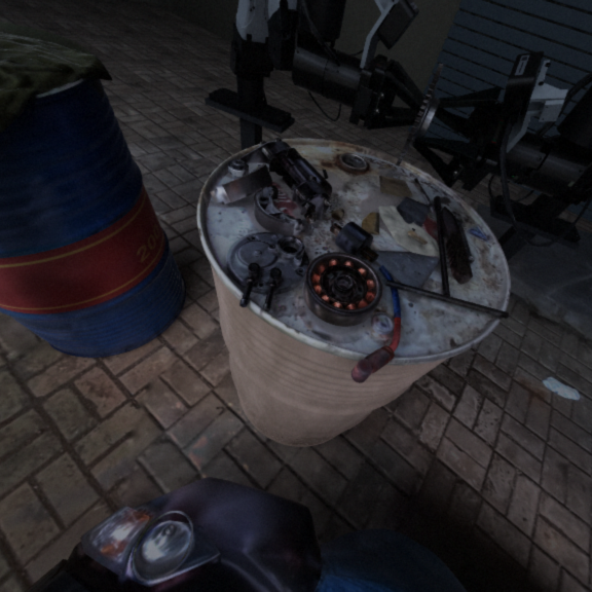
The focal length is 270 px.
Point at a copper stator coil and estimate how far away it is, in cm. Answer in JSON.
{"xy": [346, 294], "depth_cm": 36.2}
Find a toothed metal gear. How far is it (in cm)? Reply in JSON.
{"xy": [430, 107], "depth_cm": 33.7}
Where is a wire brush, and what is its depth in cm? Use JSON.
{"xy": [450, 223], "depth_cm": 53.7}
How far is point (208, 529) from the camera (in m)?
0.55
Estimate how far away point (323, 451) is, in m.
1.02
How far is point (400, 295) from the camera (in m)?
0.41
